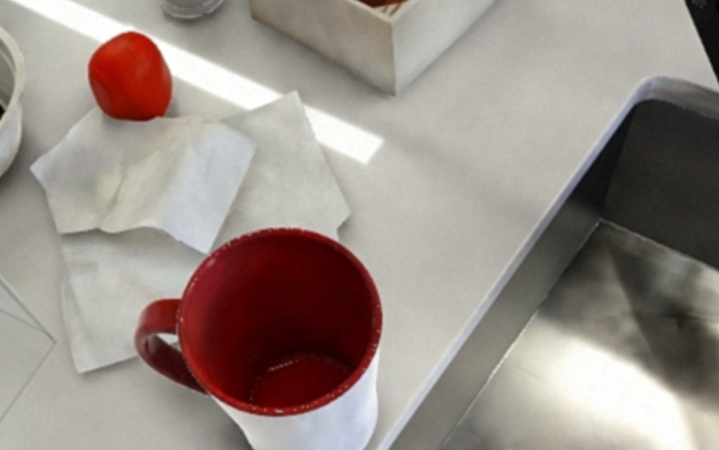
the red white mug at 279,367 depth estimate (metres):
0.46
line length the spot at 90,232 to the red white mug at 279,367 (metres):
0.16
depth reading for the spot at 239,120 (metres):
0.56
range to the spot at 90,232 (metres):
0.52
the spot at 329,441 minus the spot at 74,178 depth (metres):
-0.15
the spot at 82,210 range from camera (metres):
0.51
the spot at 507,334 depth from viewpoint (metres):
0.60
